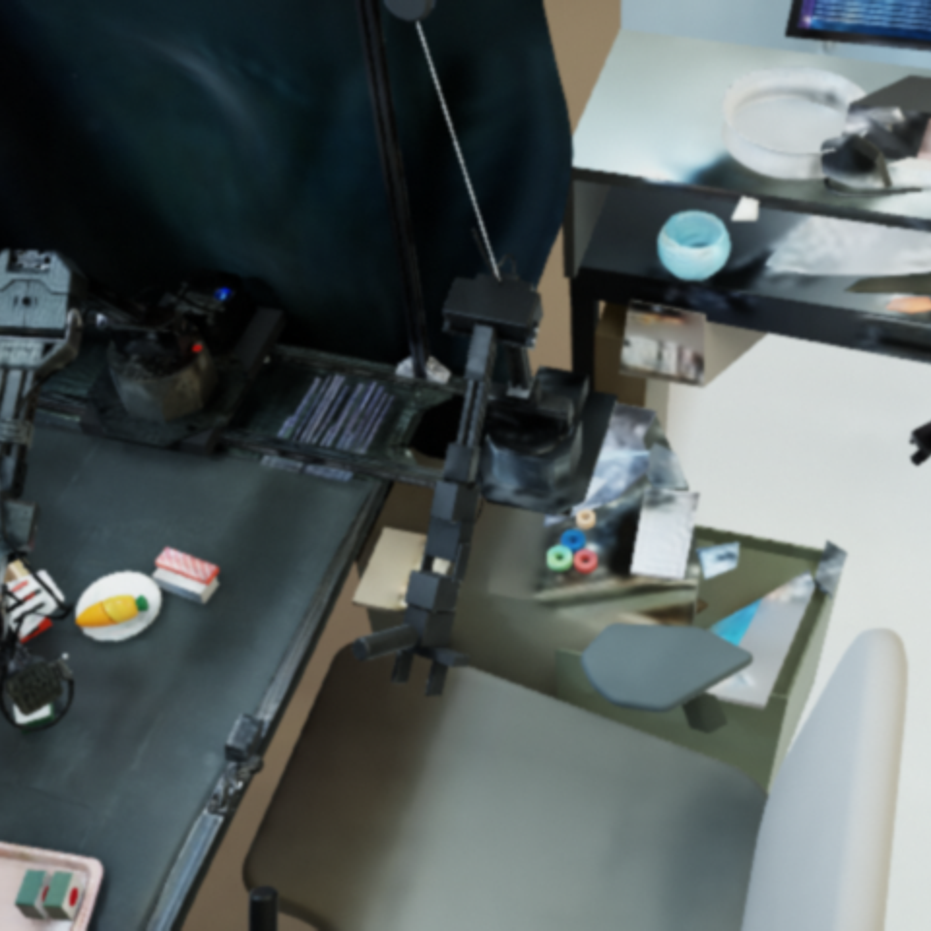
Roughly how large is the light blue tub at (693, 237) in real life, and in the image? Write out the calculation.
Real size ≈ 10.7 cm
Edges: (657, 246), (729, 246)
Size in pixels = 729 - 657 = 72 px
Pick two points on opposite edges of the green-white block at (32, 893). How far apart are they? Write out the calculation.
Real size ≈ 5.1 cm
Edges: (29, 919), (35, 871)
Size in pixels = √((35 - 29)² + (919 - 871)²) = 48 px
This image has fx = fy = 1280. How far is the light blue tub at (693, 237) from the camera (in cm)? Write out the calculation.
Distance = focal length · real size / size in pixels = 1280 · 10.7 / 72 = 190.2 cm
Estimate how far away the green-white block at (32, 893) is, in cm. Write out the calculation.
Distance = focal length · real size / size in pixels = 1280 · 5.1 / 48 = 136.0 cm
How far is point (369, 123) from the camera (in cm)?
153.1
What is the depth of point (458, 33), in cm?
144.0
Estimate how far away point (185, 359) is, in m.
1.688
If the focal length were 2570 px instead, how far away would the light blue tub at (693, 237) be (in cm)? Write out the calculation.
Distance = focal length · real size / size in pixels = 2570 · 10.7 / 72 = 381.9 cm
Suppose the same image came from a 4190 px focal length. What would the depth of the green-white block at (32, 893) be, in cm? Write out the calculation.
Distance = focal length · real size / size in pixels = 4190 · 5.1 / 48 = 445.2 cm
